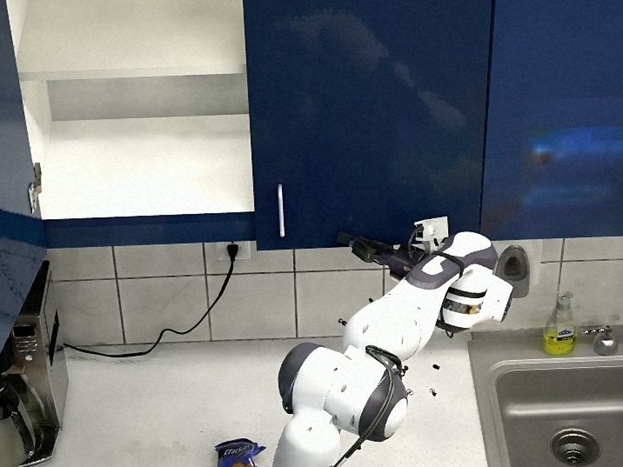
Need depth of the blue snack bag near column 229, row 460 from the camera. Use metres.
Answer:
Looking through the camera, the blue snack bag near column 229, row 460 is about 3.28 metres away.
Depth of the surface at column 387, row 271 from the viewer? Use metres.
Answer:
Relative to the camera, the surface at column 387, row 271 sits at a depth of 3.54 metres.
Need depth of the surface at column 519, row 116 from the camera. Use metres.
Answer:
The estimated depth of the surface at column 519, row 116 from the camera is 2.84 metres.
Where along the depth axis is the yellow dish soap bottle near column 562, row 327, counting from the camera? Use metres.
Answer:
In this image, the depth of the yellow dish soap bottle near column 562, row 327 is roughly 3.54 metres.
